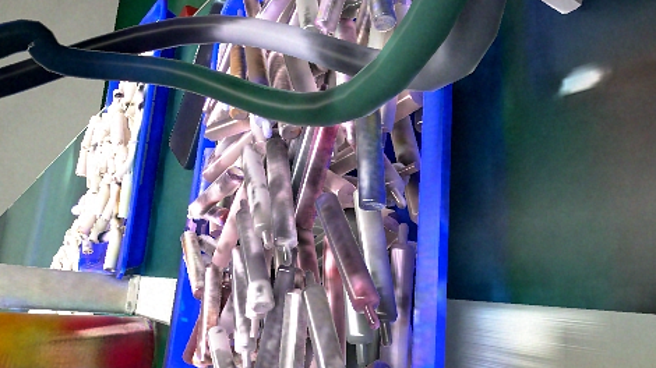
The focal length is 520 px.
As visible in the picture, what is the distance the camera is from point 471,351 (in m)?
0.20

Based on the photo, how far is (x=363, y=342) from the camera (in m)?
0.20

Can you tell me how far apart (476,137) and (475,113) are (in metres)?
0.01

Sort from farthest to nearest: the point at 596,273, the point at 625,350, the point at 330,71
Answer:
the point at 330,71, the point at 596,273, the point at 625,350

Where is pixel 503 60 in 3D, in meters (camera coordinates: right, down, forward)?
(0.075, -0.053, 0.224)

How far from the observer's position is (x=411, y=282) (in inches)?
8.13

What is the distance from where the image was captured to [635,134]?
173 millimetres

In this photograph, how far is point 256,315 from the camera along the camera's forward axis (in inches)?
9.93

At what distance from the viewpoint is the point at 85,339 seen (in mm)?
474

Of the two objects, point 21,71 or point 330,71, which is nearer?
point 21,71

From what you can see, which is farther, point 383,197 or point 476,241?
point 476,241

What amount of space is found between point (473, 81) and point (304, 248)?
110 mm

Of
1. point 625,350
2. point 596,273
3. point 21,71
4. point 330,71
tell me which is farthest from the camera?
point 330,71

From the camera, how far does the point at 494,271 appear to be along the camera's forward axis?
209 millimetres

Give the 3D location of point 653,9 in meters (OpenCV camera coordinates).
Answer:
(0.110, -0.059, 0.175)

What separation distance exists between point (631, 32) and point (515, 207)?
0.07 metres

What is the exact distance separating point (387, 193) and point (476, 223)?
0.142ft

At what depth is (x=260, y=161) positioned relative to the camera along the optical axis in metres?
0.27

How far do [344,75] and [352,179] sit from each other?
0.06 metres

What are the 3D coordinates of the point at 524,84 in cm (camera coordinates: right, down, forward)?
(8.0, -4.1, 21.3)

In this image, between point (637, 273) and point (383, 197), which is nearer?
point (637, 273)

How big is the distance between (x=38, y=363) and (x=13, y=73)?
42.2 centimetres

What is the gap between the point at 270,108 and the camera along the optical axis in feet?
0.31
